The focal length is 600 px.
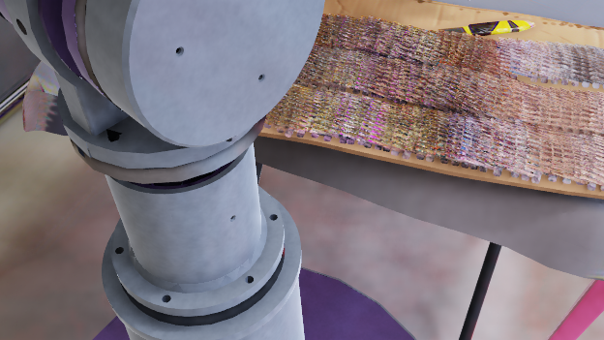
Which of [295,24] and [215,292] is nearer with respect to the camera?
[295,24]

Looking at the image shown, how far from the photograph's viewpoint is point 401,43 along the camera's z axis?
670mm

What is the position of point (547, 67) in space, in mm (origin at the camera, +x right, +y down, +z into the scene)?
(262, -110, 642)

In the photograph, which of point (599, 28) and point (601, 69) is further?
point (599, 28)

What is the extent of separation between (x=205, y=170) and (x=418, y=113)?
0.307 meters

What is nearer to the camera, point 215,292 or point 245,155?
point 245,155

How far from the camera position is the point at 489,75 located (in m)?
0.630

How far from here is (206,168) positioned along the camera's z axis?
34.1 cm

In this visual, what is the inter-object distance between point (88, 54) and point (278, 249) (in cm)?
24.4

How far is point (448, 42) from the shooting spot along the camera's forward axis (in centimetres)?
66.9

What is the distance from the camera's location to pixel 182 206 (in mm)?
373

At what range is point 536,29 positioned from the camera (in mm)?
708

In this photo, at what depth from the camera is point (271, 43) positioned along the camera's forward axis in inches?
11.65

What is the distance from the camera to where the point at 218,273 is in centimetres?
43.3

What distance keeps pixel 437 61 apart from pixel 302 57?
370mm

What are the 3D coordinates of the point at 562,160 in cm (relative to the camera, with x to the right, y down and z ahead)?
(23.6, -0.9, 54.5)

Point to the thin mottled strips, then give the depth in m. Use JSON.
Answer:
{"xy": [361, 35], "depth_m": 0.675}

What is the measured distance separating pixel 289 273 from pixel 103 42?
0.277 meters
